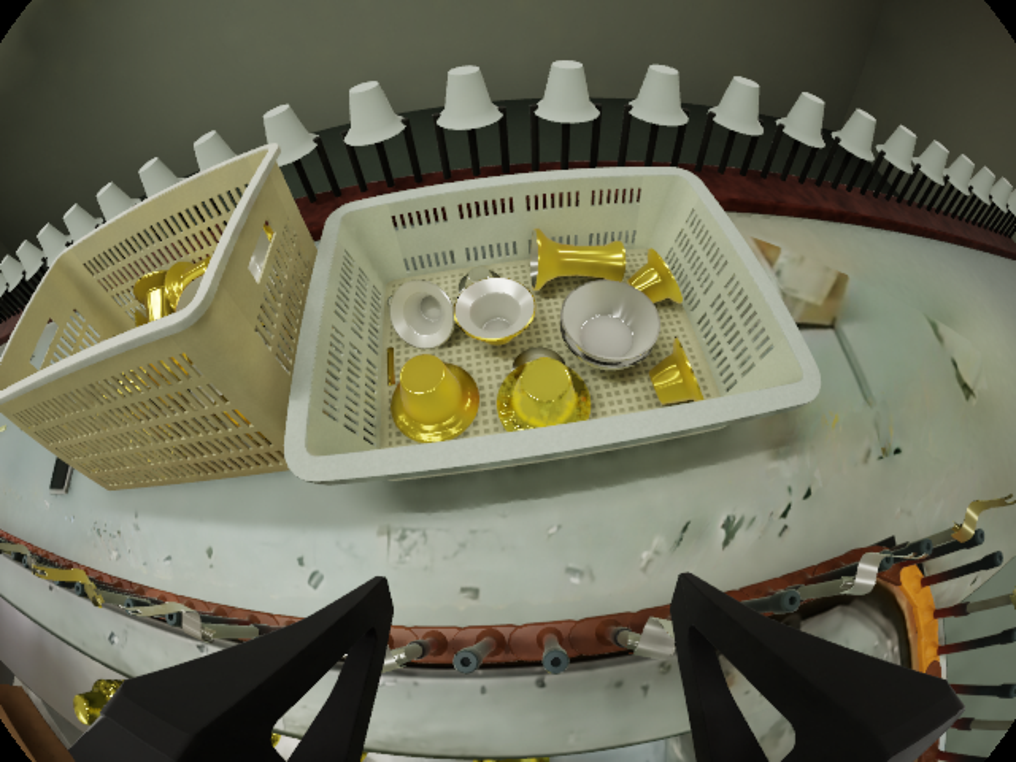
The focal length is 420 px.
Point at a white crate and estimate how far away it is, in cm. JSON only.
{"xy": [397, 459], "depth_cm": 31.5}
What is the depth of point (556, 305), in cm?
53.9
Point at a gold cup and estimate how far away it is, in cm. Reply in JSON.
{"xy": [442, 411], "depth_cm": 43.9}
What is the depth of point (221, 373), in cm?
29.8
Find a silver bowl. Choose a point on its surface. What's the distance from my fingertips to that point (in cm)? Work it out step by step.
Where the fingertips would meet: at (531, 599), depth ≈ 10.1 cm
Silver bowl: at (627, 319), depth ≈ 49.4 cm
Forward = object depth − fingertip depth = 49.4 − 10.1 = 39.3 cm
Right of the fingertips ≈ 13.9 cm
Down from the fingertips ≈ -13.2 cm
Total distance = √(forward² + right² + down²) = √(39.3² + 13.9² + (-13.2)²) = 43.7 cm
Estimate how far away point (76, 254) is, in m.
0.380
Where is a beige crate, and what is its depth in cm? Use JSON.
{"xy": [229, 340], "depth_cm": 28.8}
